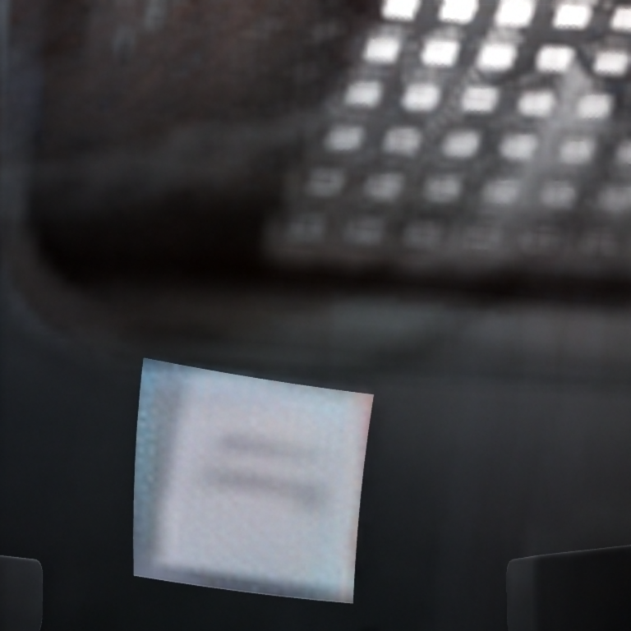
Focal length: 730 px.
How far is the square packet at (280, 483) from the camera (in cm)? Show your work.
Actual size ~ 4.9 cm
Opposite edges: (134, 469), (360, 492)
Apparent size = sqrt((360 - 134)**2 + (492 - 469)**2) = 227 px
Depth = focal length * actual size / apparent size = 730 * 4.9 / 227 = 15.8 cm
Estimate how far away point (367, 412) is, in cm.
15.6
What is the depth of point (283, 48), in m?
0.16
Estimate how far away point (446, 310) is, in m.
0.16
